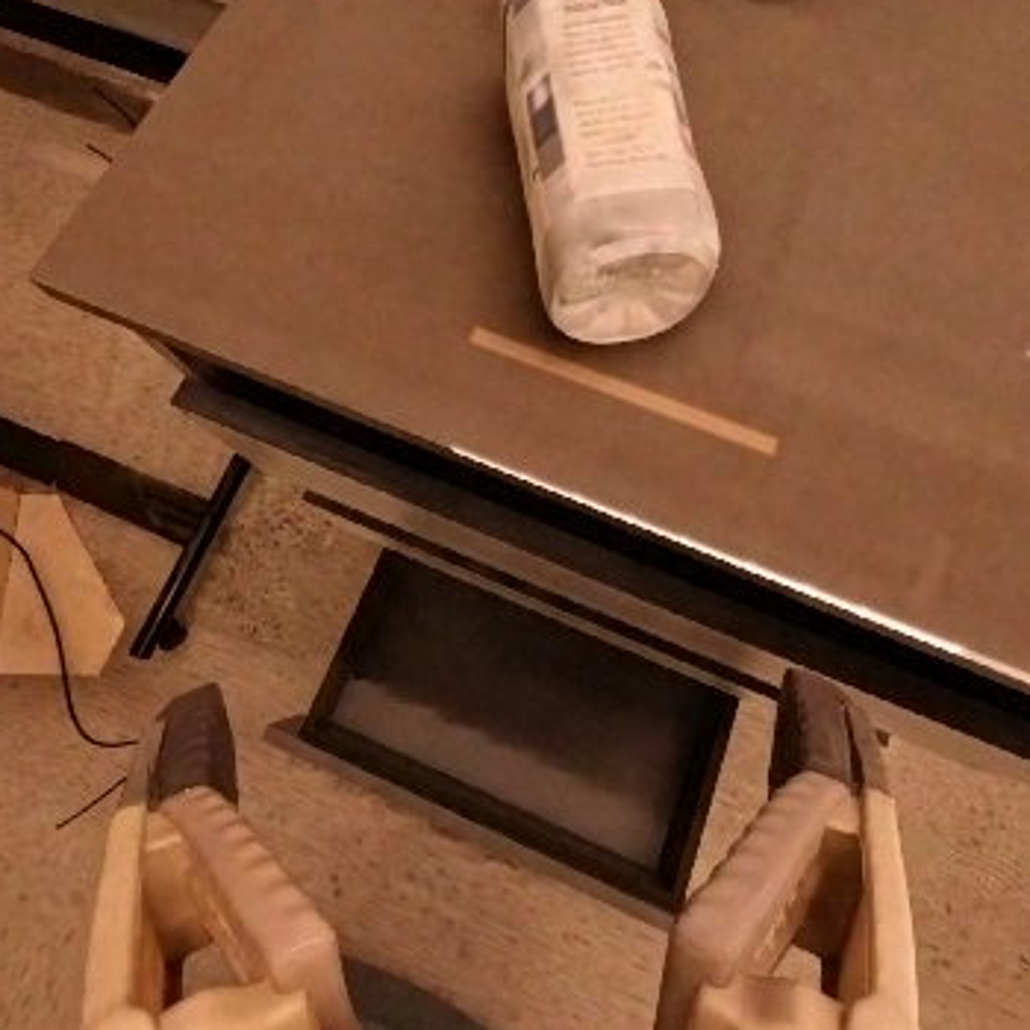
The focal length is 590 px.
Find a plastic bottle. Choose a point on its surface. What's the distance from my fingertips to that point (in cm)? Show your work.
Where the fingertips would meet: at (502, 673), depth ≈ 16.8 cm
Plastic bottle: at (640, 172), depth ≈ 19.2 cm
Forward = object depth − fingertip depth = 19.2 − 16.8 = 2.4 cm
Right of the fingertips ≈ 4.5 cm
Down from the fingertips ≈ -15.5 cm
Distance = √(forward² + right² + down²) = √(2.4² + 4.5² + (-15.5)²) = 16.3 cm
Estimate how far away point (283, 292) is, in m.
0.253
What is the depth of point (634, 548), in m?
0.351
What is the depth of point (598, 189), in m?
0.191
